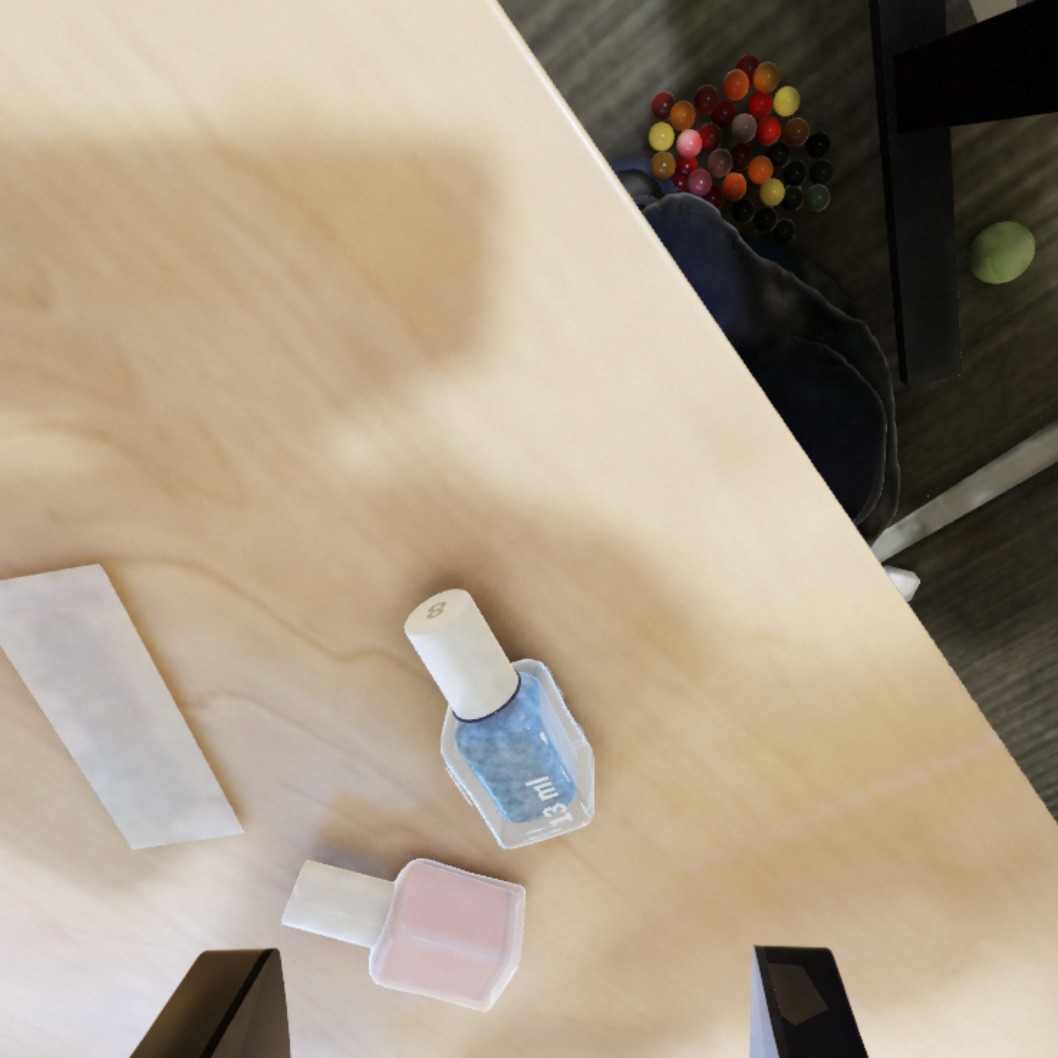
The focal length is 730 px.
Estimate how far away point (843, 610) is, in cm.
19.6
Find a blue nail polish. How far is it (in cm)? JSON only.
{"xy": [530, 750], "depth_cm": 17.7}
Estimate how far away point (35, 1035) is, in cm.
26.4
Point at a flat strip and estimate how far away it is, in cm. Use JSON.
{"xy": [148, 796], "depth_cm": 21.2}
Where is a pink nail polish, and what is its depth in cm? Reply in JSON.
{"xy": [424, 946], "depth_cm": 20.8}
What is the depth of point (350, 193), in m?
0.147
